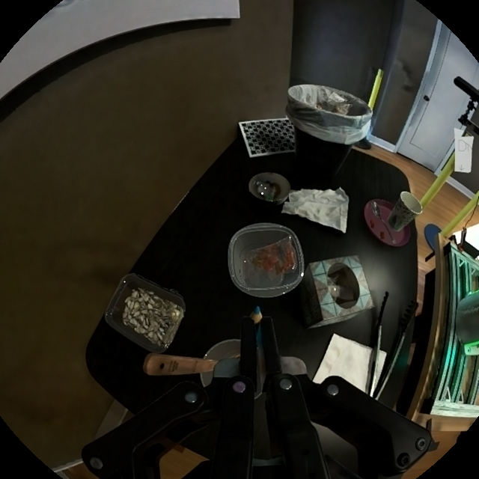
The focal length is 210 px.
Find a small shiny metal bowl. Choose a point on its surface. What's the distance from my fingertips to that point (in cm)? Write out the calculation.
Where the fingertips would meet: pixel (255, 327), depth ≈ 11.1 cm
Small shiny metal bowl: pixel (266, 188), depth ≈ 63.8 cm
Forward = object depth - fingertip depth = 63.8 - 11.1 = 52.7 cm
Right of the fingertips ≈ 7.6 cm
Down from the fingertips ≈ -21.5 cm
Total distance = √(forward² + right² + down²) = √(52.7² + 7.6² + (-21.5)²) = 57.4 cm
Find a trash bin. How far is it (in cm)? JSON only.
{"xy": [318, 153], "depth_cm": 57.0}
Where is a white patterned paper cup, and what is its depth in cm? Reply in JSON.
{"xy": [404, 216], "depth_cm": 47.3}
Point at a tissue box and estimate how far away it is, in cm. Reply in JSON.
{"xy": [316, 275], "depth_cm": 35.4}
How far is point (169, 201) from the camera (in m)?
0.60
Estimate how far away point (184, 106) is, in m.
0.47
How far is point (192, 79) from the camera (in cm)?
44.0
